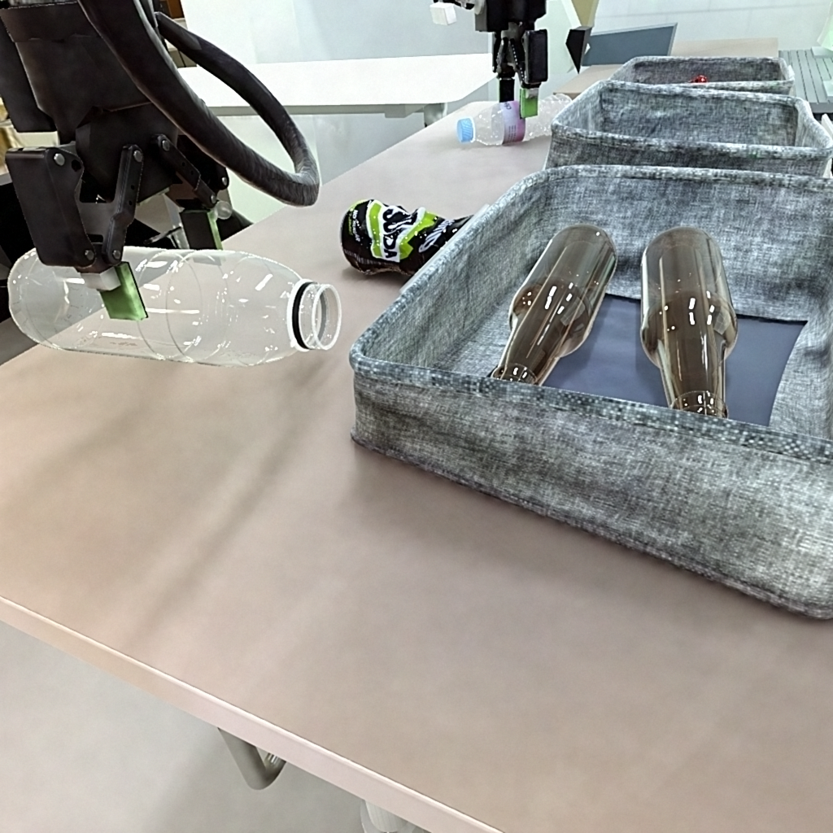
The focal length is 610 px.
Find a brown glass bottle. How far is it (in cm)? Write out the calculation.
Pixel: (581, 289)
Edges: (517, 291), (592, 322)
Size in pixels = sqrt((592 - 517)^2 + (322 - 291)^2) = 81 px
Actual size: about 5.0 cm
Distance = focal length * actual size / size in pixels = 610 * 5.0 / 81 = 37.7 cm
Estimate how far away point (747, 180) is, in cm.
41.4
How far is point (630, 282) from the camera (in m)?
0.473
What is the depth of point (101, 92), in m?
0.312
